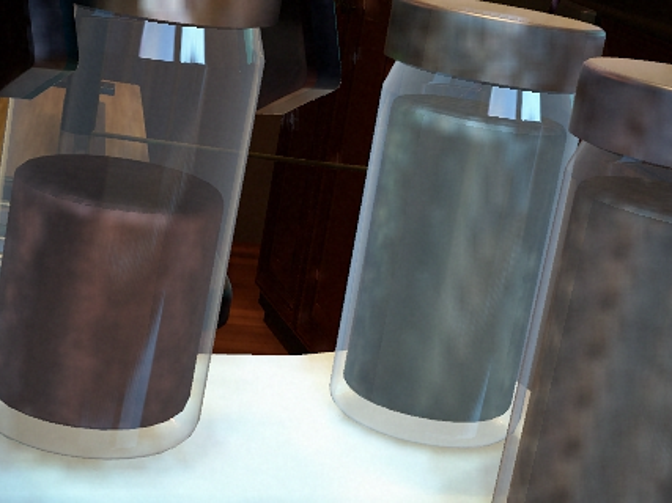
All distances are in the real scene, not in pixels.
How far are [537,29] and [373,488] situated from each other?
9.4 centimetres

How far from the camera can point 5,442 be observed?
11.62 inches

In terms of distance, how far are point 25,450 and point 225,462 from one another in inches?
1.50

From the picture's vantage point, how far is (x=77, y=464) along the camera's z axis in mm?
291

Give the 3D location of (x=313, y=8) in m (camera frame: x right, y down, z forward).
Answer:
(-0.004, -0.042, 0.269)

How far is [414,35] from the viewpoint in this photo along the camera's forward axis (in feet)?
1.024

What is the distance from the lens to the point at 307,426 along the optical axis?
331mm

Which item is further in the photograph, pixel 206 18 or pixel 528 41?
pixel 528 41

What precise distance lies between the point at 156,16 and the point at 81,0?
12mm

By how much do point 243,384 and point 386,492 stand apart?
59 mm

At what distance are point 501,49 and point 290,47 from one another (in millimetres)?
53

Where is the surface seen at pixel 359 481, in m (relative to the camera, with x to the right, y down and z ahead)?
(0.005, 0.045, 0.306)

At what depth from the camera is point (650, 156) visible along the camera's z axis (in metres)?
0.247

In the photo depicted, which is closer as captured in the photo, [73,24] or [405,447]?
[73,24]

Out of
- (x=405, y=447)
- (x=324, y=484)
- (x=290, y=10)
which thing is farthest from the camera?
(x=405, y=447)

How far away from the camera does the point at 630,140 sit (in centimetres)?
24.9

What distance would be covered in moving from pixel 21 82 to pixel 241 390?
11.8 centimetres

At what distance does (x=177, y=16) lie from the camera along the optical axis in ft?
0.811

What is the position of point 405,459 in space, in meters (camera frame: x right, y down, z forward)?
(0.014, 0.043, 0.322)

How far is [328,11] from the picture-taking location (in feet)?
0.889

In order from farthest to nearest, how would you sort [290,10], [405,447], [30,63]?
[405,447], [290,10], [30,63]

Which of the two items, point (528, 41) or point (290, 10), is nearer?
point (290, 10)

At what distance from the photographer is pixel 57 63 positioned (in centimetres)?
24.1
